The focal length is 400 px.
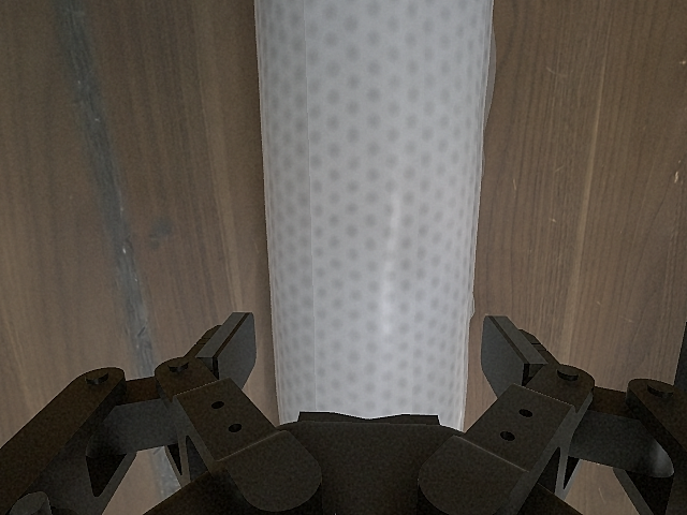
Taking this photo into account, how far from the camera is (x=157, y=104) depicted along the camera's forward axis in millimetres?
272

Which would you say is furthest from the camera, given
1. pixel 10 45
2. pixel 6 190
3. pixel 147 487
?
pixel 147 487

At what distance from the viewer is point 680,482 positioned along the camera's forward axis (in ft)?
0.249

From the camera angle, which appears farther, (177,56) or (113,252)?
(113,252)

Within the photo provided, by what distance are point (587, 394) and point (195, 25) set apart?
295mm

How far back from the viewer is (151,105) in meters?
0.272

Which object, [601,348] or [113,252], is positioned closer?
[113,252]

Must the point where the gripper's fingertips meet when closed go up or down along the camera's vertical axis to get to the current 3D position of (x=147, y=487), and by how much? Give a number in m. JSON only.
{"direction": "down", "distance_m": 0.174}

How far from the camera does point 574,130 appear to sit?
30.3cm

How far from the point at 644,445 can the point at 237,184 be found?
265mm

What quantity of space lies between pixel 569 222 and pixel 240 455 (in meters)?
0.332

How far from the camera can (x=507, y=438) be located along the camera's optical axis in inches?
2.87

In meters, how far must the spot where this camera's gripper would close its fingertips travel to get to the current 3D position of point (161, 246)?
0.206

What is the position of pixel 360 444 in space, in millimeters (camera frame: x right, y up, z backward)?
(3, -37, -78)

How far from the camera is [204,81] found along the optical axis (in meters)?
0.271

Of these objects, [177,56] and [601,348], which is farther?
[601,348]

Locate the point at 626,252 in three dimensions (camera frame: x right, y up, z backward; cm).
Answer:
(23.8, 0.4, -33.3)

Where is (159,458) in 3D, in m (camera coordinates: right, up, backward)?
(-0.159, -0.174, -0.342)

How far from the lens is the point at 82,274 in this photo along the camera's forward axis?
296mm

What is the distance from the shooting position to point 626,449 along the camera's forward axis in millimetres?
93

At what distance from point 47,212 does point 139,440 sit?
9.99 inches

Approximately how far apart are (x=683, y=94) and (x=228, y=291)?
1.253ft

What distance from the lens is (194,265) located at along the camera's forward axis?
0.302m

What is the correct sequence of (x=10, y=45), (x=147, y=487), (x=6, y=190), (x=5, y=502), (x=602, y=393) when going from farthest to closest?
(x=147, y=487) > (x=6, y=190) > (x=10, y=45) > (x=602, y=393) > (x=5, y=502)

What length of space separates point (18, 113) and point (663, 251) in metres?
0.503

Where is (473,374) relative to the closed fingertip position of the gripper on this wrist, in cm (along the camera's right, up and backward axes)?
(10.6, -7.5, -19.5)

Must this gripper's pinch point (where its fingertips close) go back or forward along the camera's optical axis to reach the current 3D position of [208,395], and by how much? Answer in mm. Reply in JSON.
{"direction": "back", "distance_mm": 70}
